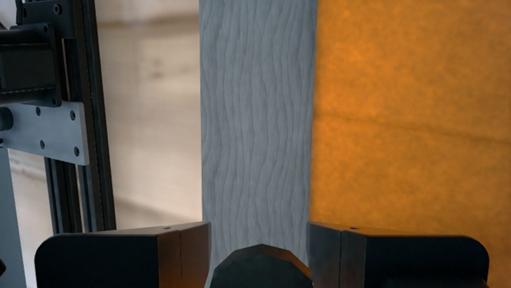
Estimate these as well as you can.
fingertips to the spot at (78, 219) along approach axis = 0.28m
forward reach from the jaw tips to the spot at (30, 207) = 0.34m
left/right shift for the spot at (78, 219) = 0.17m left
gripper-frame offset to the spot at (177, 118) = 0.06m left, 0.00m up, 0.19m forward
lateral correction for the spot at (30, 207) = Left
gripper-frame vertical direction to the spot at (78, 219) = Down
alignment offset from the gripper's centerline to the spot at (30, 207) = 0.24m left, 0.12m down
